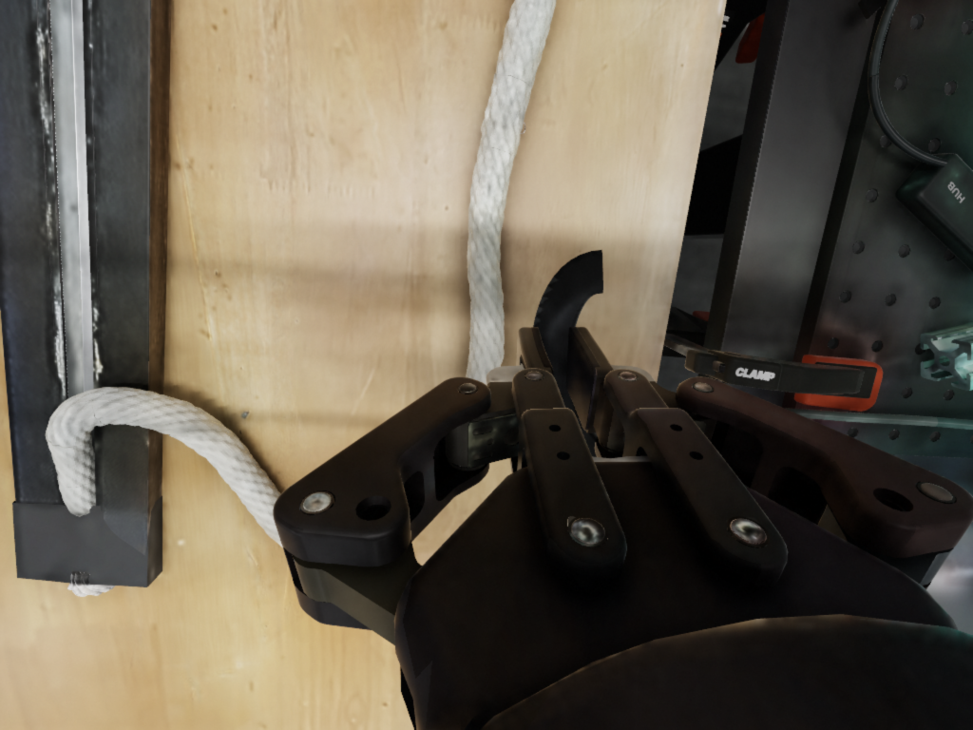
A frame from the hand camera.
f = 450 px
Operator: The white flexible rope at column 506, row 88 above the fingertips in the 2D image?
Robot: Yes.
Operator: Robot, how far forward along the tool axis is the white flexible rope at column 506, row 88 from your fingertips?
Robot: ~0.093 meters.
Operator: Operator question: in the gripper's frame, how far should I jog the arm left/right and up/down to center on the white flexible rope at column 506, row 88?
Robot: Left 0.012 meters, up 0.090 meters.
